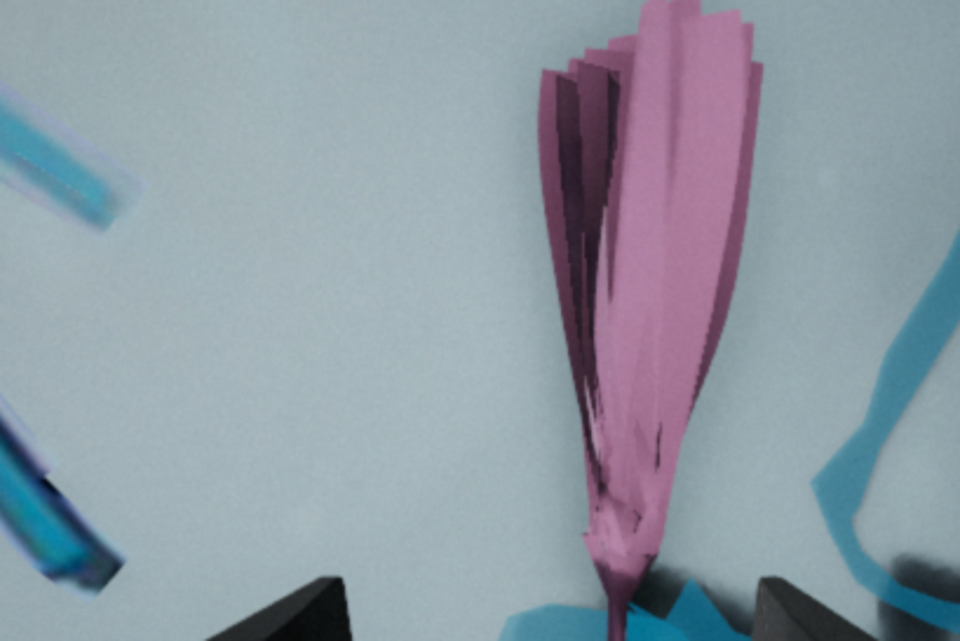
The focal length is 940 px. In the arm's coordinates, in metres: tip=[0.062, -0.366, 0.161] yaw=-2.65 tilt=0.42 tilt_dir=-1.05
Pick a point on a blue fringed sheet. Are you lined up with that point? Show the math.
Blue fringed sheet: pixel (695, 625)
Going straight down, the gripper lands at: (568, 530)
Gap right in the image ≈ 0.027 m
Gap up in the image ≈ -0.019 m
Image right, in the arm's axes = (cos(yaw), sin(yaw)) = (cos(-2.65), sin(-2.65)) = (-0.882, -0.472)
Image up, in the arm's axes = (-sin(yaw), cos(yaw)) = (0.472, -0.882)
Move = gap right × image right + gap up × image up = 0.027 × (-0.882, -0.472) + (-0.019) × (0.472, -0.882) = (-0.033, 0.004) m
New position = tip + move = (0.062, -0.366) + (-0.033, 0.004) = (0.029, -0.362) m
Distance to move = √((-0.033)² + 0.004²) = 0.033 m
Lined up (within 0.02 m)? 0.033 ≥ 0.02, so no
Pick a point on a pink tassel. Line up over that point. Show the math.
Pink tassel: pixel (637, 320)
Going straight down, the gripper lands at: (568, 530)
Gap right in the image ≈ 0.013 m
Gap up in the image ≈ 0.042 m
Image right, in the arm's axes = (cos(yaw), sin(yaw)) = (cos(-2.65), sin(-2.65)) = (-0.882, -0.472)
Image up, in the arm's axes = (-sin(yaw), cos(yaw)) = (0.472, -0.882)
Move = gap right × image right + gap up × image up = 0.013 × (-0.882, -0.472) + 0.042 × (0.472, -0.882) = (0.008, -0.043) m
New position = tip + move = (0.062, -0.366) + (0.008, -0.043) = (0.070, -0.409) m
Distance to move = √(0.008² + (-0.043)²) = 0.044 m
Lined up to begin with (within 0.02 m)? 0.044 ≥ 0.02, so no
